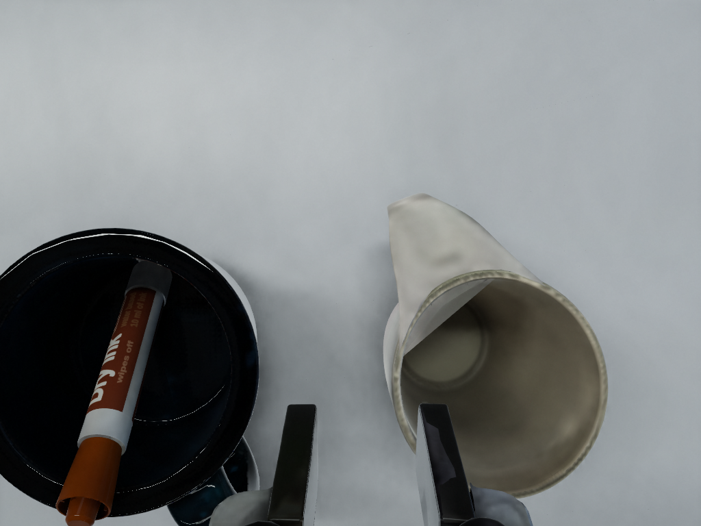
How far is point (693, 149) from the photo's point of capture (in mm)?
343

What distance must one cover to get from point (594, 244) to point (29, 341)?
281 mm

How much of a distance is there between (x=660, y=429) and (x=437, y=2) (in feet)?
0.87

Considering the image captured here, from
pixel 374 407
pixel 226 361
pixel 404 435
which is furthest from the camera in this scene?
pixel 374 407

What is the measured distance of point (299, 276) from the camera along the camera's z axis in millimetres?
319

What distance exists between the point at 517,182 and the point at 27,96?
25.6cm

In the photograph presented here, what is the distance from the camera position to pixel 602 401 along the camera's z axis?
0.23 m

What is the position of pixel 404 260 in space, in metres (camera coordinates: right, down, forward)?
(0.021, -0.001, 0.231)

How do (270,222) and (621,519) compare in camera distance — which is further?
(621,519)

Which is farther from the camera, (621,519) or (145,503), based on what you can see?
(621,519)

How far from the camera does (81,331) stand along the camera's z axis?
0.964 feet

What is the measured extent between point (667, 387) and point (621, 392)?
0.090 ft

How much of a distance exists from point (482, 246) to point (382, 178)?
0.343ft

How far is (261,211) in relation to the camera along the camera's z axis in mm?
317

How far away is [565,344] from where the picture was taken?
24.9cm

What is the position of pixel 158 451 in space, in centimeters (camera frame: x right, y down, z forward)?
(-8.1, 8.0, 26.0)

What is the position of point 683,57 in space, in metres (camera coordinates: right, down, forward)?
(0.186, -0.115, 0.343)

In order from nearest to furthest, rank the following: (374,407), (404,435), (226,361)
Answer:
(404,435) → (226,361) → (374,407)

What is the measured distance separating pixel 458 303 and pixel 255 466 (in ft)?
0.45

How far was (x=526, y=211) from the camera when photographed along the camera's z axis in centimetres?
33.3

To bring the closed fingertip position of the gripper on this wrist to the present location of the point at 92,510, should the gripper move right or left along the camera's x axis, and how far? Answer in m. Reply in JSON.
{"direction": "left", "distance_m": 0.090}

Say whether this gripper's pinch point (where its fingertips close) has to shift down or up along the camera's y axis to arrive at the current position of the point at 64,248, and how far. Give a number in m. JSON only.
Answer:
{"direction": "up", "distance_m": 0.049}

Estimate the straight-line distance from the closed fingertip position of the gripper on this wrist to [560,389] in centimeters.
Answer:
13.1

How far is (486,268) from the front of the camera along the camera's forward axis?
228mm

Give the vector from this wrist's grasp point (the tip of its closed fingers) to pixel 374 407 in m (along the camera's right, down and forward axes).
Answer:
(0.009, 0.032, 0.167)

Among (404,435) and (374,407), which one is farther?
(374,407)

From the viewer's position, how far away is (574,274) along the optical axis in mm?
336
